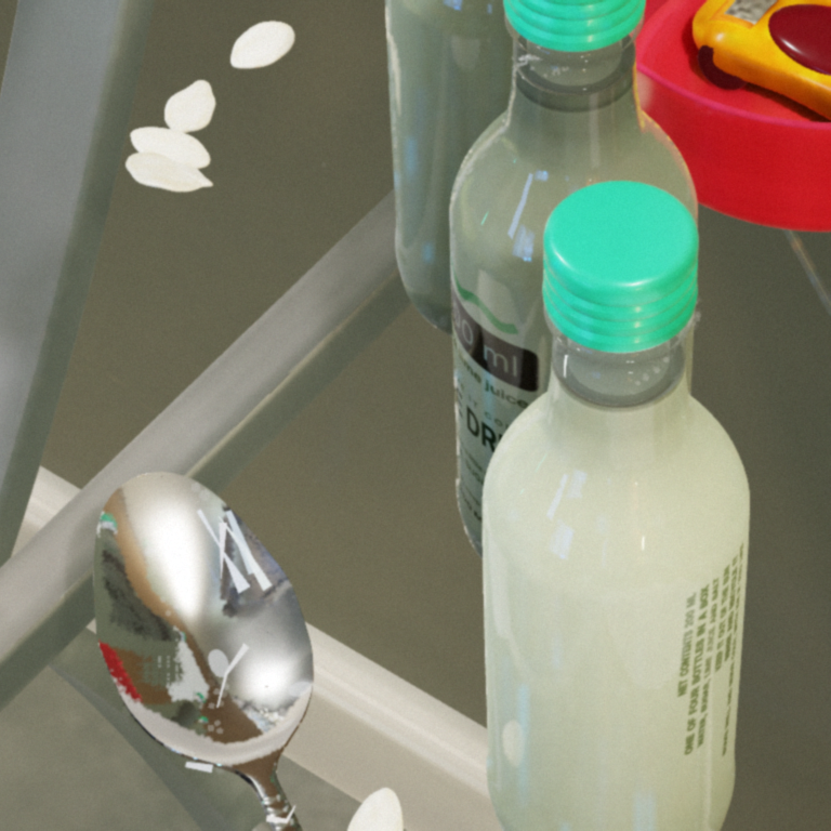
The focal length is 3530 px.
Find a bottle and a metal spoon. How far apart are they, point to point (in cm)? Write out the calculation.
Bottle: pixel (571, 535), depth: about 61.8 cm
Metal spoon: pixel (235, 686), depth: about 73.4 cm
Difference in the image plane: about 7.0 cm
Depth difference = 73.4 - 61.8 = 11.6 cm
Distance = sqrt(difference in the image plane^2 + depth difference^2) = sqrt(7.0^2 + 11.6^2) = 13.5 cm
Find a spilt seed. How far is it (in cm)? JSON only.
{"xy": [272, 36], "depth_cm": 86.1}
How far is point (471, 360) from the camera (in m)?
0.702
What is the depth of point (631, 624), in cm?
62.7
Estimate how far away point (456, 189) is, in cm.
68.4
